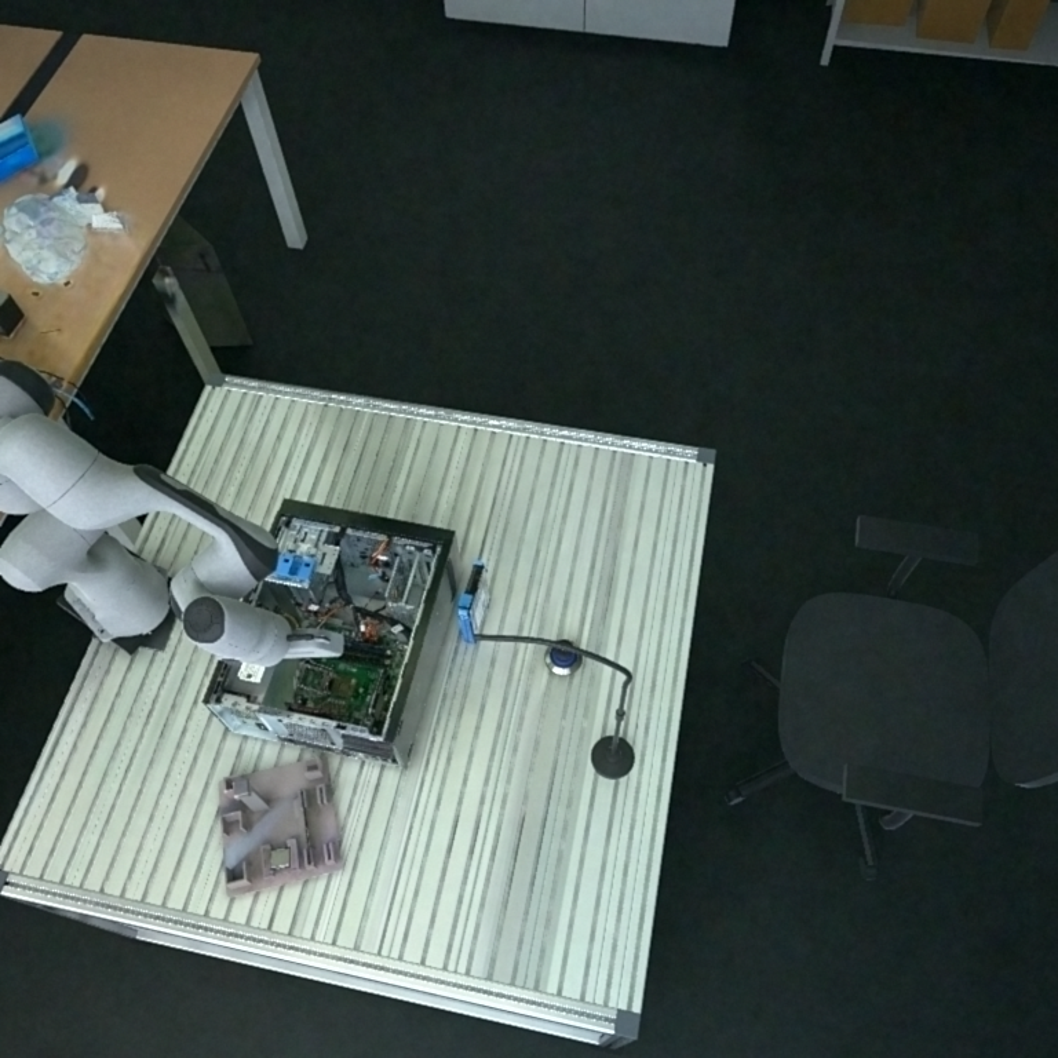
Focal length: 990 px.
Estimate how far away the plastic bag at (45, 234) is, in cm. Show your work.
Actual span ≈ 19.9 cm
Edges: (15, 261), (70, 213)
Apparent span = sqrt((70 - 15)^2 + (261 - 213)^2) = 73 px
Distance from the camera = focal length * actual span / apparent span = 990 * 19.9 / 73 = 269.9 cm
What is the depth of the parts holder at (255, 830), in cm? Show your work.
Actual span ≈ 21.5 cm
Edges: (269, 768), (284, 884)
Apparent span = sqrt((284 - 269)^2 + (884 - 768)^2) = 117 px
Distance from the camera = focal length * actual span / apparent span = 990 * 21.5 / 117 = 181.9 cm
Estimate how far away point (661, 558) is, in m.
2.083
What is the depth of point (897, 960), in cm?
242.6
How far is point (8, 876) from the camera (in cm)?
180.1
